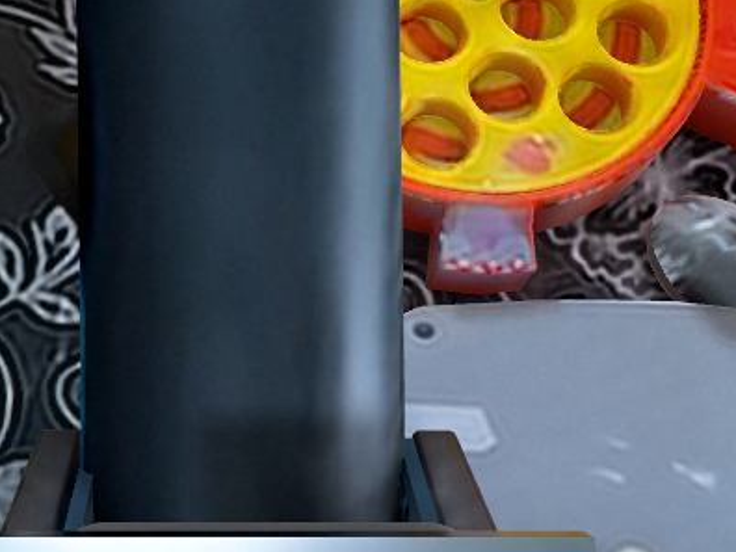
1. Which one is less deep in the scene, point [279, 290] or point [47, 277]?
point [279, 290]
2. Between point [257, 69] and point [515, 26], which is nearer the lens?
point [257, 69]
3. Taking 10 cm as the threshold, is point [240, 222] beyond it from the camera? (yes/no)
Yes.
